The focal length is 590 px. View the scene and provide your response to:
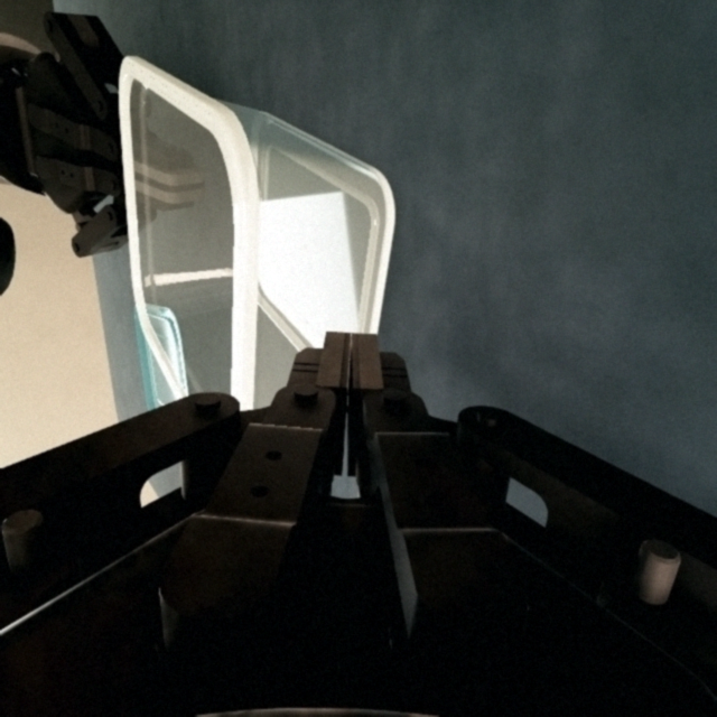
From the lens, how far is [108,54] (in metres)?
0.29

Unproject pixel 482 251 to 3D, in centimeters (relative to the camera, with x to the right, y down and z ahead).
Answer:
(3.1, -2.7, 15.0)

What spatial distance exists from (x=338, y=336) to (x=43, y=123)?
24.6cm

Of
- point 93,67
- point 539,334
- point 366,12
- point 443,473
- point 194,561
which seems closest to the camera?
point 194,561

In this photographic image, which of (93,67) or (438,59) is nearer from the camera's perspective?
(438,59)

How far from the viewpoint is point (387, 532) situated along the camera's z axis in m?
0.08

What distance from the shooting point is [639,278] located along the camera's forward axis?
0.372ft

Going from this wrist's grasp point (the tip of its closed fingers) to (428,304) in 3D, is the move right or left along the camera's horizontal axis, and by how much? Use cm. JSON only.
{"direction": "right", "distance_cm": 2.3}

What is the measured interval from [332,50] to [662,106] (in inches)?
4.98

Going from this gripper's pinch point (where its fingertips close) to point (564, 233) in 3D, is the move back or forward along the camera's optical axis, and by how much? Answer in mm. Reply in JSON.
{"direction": "back", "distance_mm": 29}

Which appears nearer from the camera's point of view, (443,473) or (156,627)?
(156,627)

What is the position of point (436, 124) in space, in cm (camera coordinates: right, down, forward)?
(2.1, -6.2, 15.8)

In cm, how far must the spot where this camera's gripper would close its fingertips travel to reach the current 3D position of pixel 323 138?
10.1

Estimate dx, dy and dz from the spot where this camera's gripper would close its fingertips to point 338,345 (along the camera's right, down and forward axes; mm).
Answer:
(-2, -8, -10)

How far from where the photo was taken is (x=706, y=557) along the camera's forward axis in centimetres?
8.0

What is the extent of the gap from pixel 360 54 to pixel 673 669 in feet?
0.58

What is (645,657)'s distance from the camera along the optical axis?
0.07 meters

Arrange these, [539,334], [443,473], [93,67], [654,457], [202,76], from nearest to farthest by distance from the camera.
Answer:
[443,473], [654,457], [539,334], [93,67], [202,76]

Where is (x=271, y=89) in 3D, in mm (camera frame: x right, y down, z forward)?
(-36, -111, 243)

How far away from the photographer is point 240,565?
63 mm

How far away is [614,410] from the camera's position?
4.84 inches

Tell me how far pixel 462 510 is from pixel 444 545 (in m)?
0.01

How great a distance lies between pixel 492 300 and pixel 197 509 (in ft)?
0.28

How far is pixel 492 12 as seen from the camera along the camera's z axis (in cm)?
13.5

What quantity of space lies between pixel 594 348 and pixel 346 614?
0.08 meters

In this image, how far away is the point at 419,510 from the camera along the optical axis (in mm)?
78

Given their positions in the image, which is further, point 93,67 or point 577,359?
point 93,67
